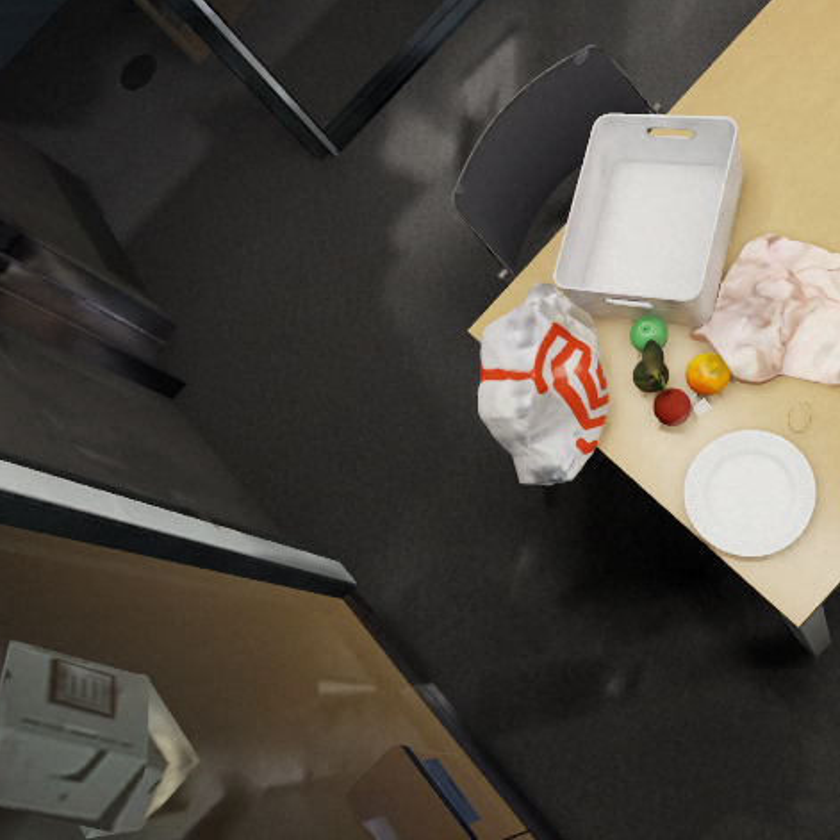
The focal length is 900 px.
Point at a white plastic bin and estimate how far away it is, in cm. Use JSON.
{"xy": [639, 207], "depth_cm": 190.5}
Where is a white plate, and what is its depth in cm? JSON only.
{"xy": [760, 482], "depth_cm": 165.1}
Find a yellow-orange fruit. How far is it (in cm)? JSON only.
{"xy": [705, 368], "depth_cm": 168.8}
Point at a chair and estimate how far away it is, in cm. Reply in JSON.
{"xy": [551, 141], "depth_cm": 198.1}
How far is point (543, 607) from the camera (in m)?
2.745
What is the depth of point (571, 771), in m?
2.572
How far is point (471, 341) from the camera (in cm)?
311.3
